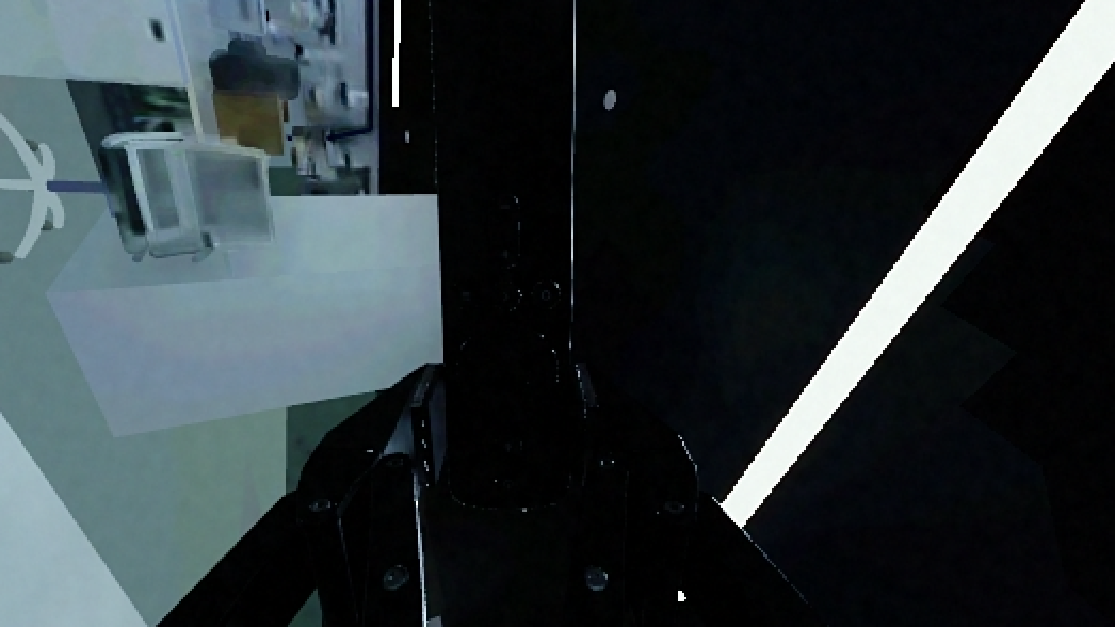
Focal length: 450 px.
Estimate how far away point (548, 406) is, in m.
0.130
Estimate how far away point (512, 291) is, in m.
0.122
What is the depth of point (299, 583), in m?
0.087
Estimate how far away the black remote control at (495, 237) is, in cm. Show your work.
True span ≈ 3.6 cm
Edges: (439, 237), (573, 237)
Span in pixels = 573 − 439 = 134 px
Depth = focal length × true span ÷ span in pixels = 450 × 3.6 ÷ 134 = 12.1 cm
